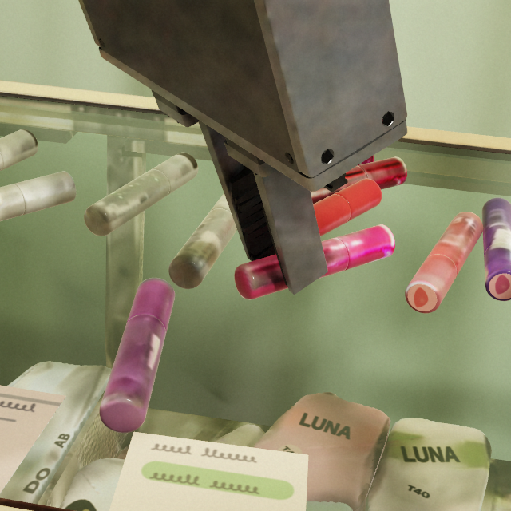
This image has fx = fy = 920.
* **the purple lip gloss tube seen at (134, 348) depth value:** 14 in
